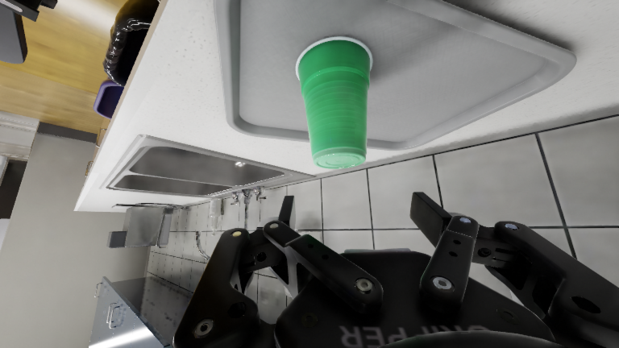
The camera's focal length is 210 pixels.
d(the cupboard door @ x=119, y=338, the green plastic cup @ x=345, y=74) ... 167.8 centimeters
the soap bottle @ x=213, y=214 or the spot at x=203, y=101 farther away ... the soap bottle @ x=213, y=214
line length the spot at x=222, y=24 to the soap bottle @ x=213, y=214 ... 127.4 centimeters
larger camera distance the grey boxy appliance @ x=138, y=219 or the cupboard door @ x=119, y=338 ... the grey boxy appliance
